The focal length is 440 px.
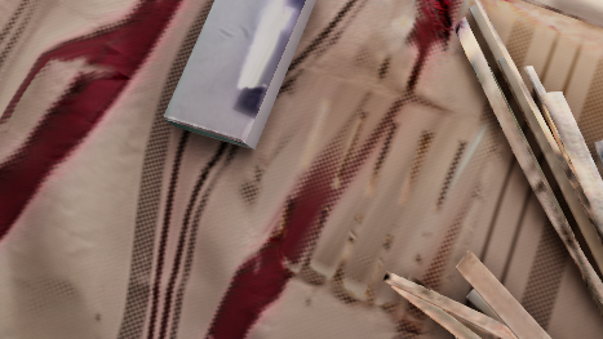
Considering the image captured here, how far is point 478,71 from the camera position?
0.233 metres

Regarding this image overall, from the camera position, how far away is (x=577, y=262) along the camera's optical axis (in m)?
0.205

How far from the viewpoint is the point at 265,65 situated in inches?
8.88

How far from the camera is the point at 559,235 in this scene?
0.209 meters

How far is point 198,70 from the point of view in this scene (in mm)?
227

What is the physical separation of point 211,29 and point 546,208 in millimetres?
188

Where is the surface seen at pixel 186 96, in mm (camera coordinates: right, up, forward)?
(-55, 34, 223)

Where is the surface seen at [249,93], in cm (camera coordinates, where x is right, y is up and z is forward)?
(-2.4, 3.5, 22.2)

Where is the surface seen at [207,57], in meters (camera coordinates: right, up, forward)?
(-0.045, 0.053, 0.229)

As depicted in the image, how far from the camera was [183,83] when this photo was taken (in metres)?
0.225

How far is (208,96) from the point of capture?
0.731ft

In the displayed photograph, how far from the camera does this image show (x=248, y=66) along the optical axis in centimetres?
22.6

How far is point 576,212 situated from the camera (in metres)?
0.209
